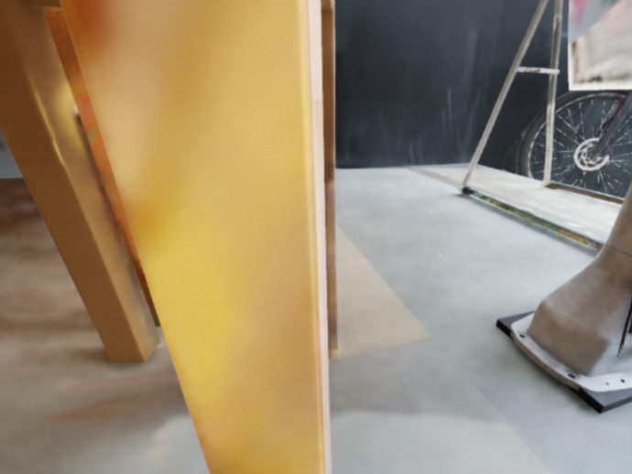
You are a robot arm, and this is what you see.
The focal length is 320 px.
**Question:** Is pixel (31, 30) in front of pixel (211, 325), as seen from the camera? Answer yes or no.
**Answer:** no

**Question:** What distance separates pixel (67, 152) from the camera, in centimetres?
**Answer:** 34.5

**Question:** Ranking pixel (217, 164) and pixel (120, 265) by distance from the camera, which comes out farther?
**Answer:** pixel (120, 265)

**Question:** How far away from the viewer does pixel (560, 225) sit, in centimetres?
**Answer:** 77.5

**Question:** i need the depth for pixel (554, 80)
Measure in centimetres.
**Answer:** 111.8

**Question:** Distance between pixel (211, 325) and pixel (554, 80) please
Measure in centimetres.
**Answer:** 147.5

